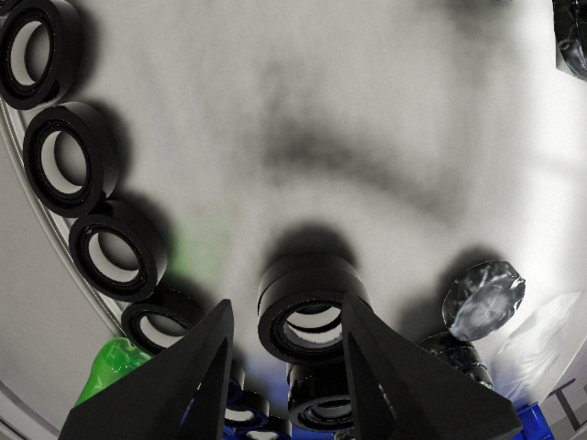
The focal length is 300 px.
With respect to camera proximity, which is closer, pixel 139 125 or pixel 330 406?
pixel 139 125

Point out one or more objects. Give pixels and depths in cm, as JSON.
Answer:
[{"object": "black ring", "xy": [103, 218], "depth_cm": 15.4}]

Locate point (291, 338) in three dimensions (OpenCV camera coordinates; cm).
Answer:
(-0.1, 7.7, 18.0)

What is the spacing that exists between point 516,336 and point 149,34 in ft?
1.387

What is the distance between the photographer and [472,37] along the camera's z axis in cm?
12.6

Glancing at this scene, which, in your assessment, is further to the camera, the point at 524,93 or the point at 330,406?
the point at 330,406

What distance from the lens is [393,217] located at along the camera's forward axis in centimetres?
18.0

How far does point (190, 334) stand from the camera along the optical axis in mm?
78

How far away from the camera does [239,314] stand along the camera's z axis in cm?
21.8

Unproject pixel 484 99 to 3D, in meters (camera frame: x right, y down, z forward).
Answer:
(0.116, -0.073, 0.143)

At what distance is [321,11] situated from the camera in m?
0.124

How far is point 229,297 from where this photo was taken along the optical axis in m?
0.209

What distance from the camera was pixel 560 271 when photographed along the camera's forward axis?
209 mm

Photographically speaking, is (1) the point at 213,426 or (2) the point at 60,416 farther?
(2) the point at 60,416

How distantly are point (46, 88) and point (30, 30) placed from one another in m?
0.056

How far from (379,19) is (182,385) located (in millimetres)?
173

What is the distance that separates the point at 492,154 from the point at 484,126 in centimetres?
2.1

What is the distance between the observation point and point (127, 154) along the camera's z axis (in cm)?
15.8
